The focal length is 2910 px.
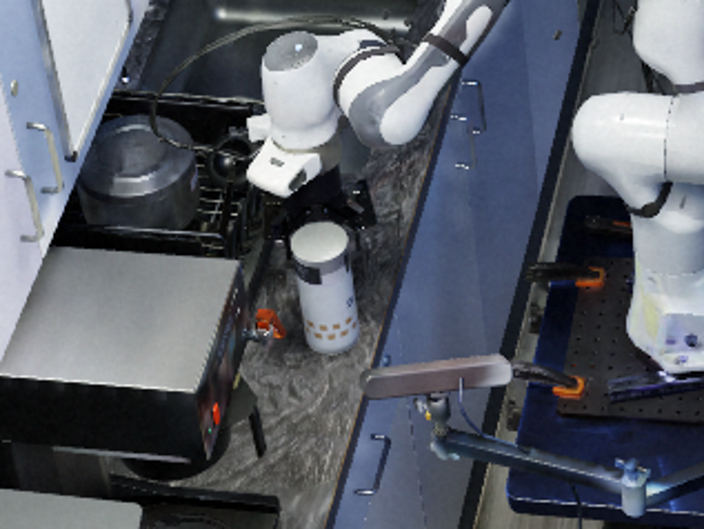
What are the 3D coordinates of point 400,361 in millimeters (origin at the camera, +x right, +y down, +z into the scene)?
(70, 138, 4161)

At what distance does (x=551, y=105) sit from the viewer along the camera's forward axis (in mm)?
5283

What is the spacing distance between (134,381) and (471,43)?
64.2 centimetres

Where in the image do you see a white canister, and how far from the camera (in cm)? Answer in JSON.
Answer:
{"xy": [329, 265], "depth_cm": 383.8}

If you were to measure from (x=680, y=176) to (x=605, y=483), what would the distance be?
0.538m

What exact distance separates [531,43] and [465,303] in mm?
630

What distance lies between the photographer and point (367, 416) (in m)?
3.984

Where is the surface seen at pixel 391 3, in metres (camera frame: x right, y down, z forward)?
(0.064, -0.418, 4.656)

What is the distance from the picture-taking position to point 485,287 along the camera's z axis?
15.690 ft

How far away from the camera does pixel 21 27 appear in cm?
332.8

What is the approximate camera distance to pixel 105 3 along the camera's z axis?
3.603 meters

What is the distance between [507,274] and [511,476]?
43.94 inches

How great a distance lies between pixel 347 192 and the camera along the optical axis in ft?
12.457

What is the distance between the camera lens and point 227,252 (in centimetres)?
391.9

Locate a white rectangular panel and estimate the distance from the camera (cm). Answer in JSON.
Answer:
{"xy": [56, 7], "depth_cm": 341.8}

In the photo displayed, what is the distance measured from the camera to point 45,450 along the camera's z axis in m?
3.478
